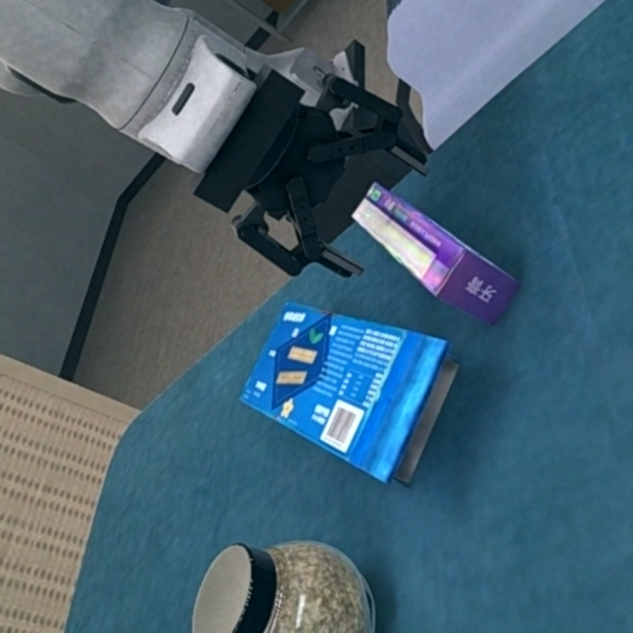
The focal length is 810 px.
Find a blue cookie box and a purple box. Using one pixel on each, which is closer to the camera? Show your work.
Blue cookie box: pixel (377, 403), depth ≈ 54.7 cm
Purple box: pixel (391, 214), depth ≈ 66.1 cm
Depths: 54.7 < 66.1
Answer: blue cookie box
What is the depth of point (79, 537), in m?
1.338
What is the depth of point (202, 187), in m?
0.491
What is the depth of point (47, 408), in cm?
141.1
